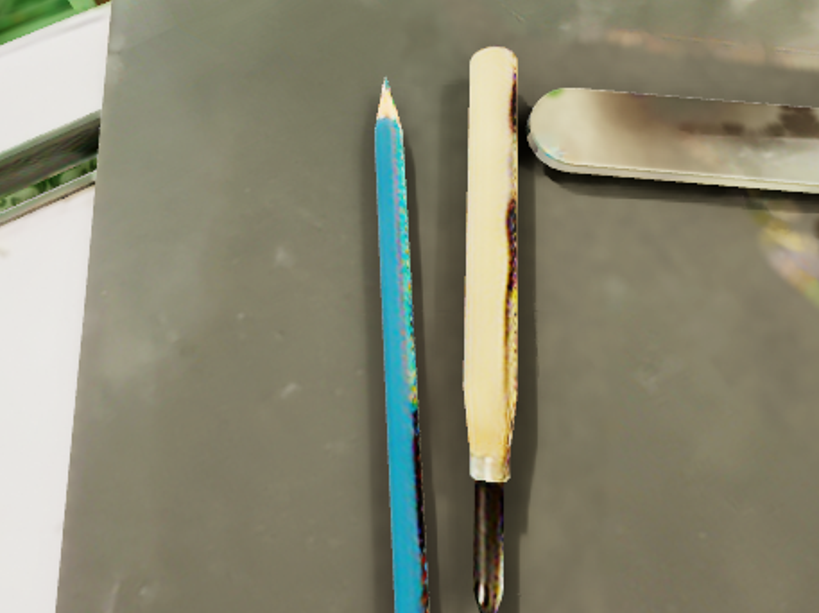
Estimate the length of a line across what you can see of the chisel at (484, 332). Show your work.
Real span ≈ 1.2 cm
Endpoints: (464, 332), (517, 332)
Span in pixels = 517 - 464 = 53 px
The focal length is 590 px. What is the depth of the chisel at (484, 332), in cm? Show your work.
Distance from the camera = focal length * real span / span in pixels = 590 * 1.2 / 53 = 13.4 cm
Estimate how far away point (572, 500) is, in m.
0.14
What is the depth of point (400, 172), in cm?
15.3
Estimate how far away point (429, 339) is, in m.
0.15
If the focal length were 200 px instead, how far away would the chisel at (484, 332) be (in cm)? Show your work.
Distance from the camera = focal length * real span / span in pixels = 200 * 1.2 / 53 = 4.5 cm
